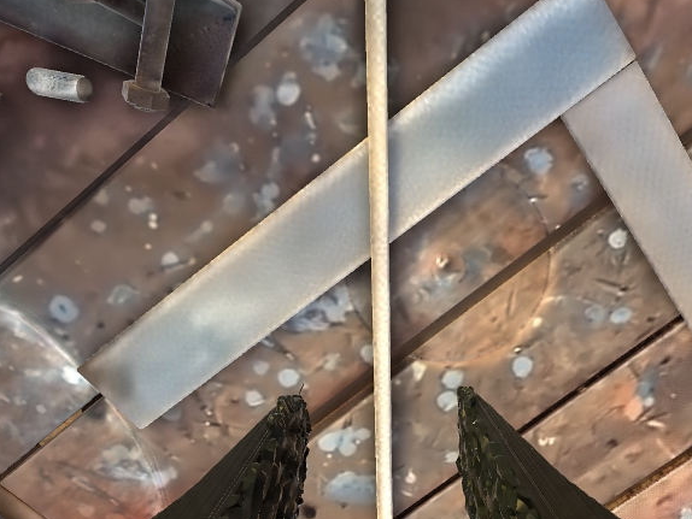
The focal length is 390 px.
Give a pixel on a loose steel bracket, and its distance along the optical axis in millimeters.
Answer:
[160, 12], 133 millimeters

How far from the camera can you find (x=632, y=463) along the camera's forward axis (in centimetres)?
19.8

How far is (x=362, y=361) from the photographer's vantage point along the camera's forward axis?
19.5cm

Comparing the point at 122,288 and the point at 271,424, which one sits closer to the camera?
the point at 271,424

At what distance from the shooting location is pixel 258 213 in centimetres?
17.8

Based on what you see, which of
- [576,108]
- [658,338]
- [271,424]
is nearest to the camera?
[271,424]

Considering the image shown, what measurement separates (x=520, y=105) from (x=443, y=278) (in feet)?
0.27

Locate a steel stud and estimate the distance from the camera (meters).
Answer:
[62, 82], 0.161 meters

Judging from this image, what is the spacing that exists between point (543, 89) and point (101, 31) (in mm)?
174

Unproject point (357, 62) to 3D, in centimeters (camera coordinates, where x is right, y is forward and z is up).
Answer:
(0.5, 15.7, 8.2)

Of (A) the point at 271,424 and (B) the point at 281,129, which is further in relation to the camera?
(B) the point at 281,129

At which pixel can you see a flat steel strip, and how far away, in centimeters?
(235, 306), 18.7 centimeters

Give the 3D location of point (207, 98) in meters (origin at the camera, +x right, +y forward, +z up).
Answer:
(-0.054, 0.160, 0.065)

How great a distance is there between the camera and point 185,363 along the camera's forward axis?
0.647ft

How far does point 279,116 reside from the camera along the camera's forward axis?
0.545 ft

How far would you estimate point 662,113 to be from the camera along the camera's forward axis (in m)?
0.15

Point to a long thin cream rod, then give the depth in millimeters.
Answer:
(375, 27), 144 millimeters

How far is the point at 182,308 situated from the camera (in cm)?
19.0

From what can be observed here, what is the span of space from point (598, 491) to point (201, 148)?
26.5 centimetres

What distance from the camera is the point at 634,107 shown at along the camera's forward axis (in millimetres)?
148

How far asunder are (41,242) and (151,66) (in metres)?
0.10
